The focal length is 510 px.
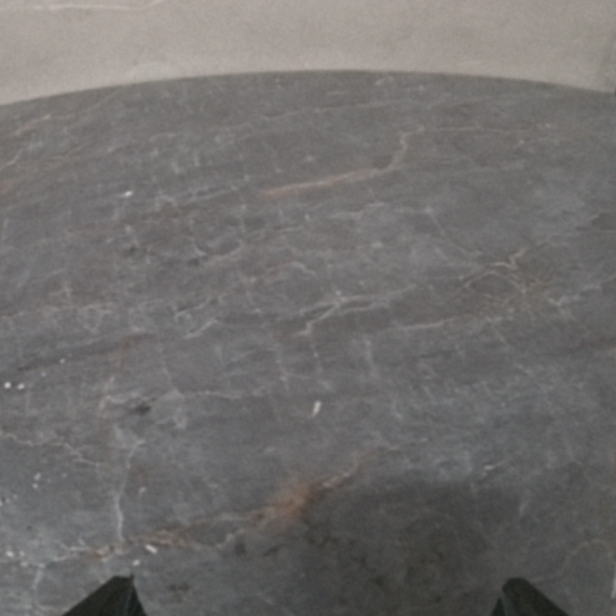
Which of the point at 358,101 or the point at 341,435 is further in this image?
the point at 358,101

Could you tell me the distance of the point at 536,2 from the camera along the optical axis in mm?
354

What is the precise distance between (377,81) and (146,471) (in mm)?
323

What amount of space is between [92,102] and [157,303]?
246mm

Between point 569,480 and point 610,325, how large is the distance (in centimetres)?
8.4

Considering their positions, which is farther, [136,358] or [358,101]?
[358,101]

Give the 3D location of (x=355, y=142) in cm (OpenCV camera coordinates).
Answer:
(2.9, -10.3, 30.8)

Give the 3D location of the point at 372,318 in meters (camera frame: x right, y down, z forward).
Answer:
(0.028, 0.004, 0.217)

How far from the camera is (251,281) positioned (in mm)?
234

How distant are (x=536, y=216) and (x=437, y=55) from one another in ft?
0.730

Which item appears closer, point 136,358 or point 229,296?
point 136,358

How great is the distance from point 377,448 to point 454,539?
43 millimetres

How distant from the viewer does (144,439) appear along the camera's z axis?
18.3cm

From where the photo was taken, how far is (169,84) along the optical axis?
38.1 centimetres

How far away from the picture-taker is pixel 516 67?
15.80 inches

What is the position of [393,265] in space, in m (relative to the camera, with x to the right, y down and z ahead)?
(0.040, -0.020, 0.237)

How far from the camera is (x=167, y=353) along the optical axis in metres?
0.209

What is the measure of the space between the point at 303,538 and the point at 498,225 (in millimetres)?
184

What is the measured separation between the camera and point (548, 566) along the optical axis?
0.144 m

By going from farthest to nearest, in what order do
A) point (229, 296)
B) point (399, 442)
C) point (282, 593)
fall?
point (229, 296)
point (399, 442)
point (282, 593)

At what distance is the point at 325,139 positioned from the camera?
1.022 ft

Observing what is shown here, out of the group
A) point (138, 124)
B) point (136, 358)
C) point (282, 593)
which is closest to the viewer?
point (282, 593)

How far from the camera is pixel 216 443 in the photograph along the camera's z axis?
18.2cm
